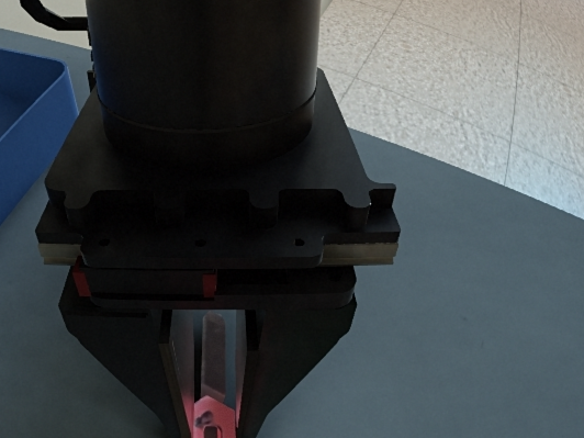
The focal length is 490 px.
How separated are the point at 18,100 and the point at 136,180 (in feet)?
0.673

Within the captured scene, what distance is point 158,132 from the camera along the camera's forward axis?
0.335 ft

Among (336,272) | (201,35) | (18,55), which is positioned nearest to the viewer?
(201,35)

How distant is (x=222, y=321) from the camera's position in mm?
186

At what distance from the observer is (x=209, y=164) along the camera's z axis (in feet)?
0.350

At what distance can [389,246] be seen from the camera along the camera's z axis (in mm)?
107

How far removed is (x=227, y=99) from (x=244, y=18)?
0.018 m

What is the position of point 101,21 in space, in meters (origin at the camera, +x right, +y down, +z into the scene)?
(-0.039, -0.042, 0.091)

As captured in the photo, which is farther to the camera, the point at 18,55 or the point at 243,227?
the point at 18,55

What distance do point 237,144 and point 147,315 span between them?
0.142 ft

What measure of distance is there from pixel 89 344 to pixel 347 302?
0.064 m

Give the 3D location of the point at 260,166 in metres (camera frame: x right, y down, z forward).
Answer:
(-0.007, -0.012, 0.111)

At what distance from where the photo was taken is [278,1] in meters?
0.090

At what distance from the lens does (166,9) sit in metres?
0.084

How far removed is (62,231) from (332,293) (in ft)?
0.197

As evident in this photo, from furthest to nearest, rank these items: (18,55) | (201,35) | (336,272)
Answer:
(18,55)
(336,272)
(201,35)

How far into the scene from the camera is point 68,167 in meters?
0.106

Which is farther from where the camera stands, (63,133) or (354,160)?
(63,133)

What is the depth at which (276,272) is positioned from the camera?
112 millimetres

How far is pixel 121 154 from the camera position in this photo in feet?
0.366

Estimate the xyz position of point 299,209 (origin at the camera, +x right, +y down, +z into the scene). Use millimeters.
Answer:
(2, -2, 109)

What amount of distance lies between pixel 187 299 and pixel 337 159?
47 millimetres
